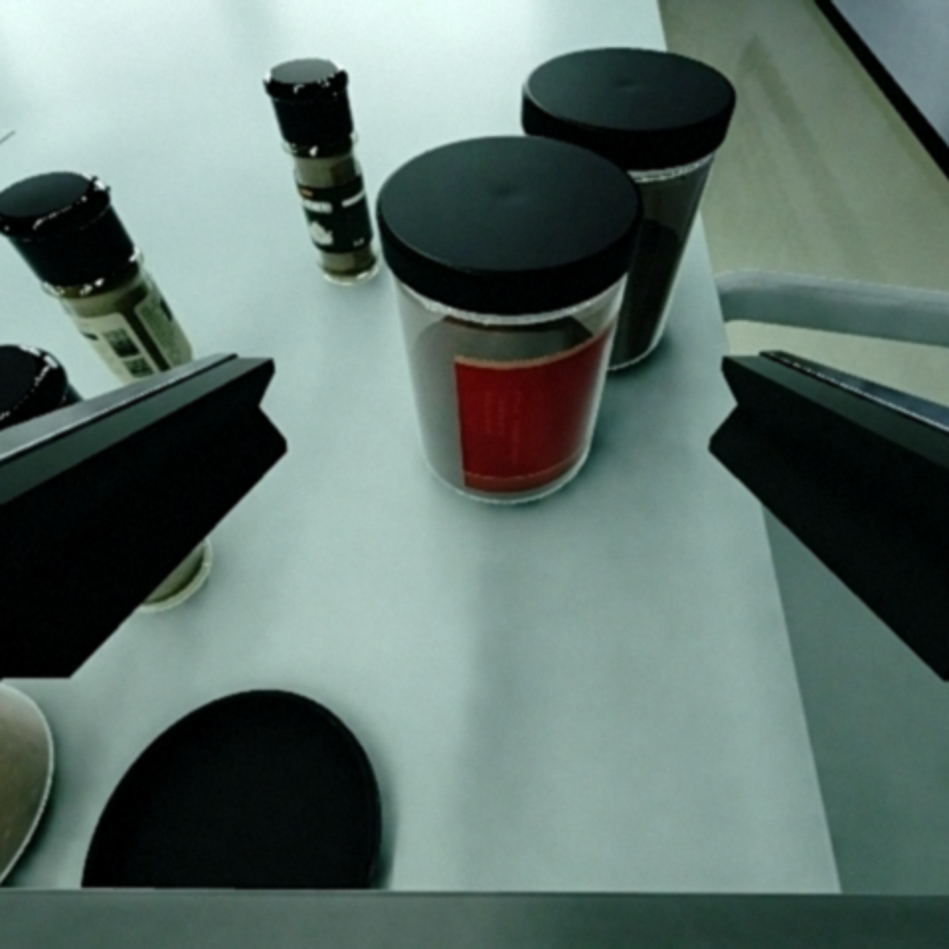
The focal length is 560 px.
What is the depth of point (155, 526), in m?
0.08
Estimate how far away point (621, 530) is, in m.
0.24
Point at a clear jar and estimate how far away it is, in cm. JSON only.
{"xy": [509, 386], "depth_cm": 18.9}
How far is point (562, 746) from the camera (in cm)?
19.5
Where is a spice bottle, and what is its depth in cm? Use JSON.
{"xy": [348, 263], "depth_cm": 33.5}
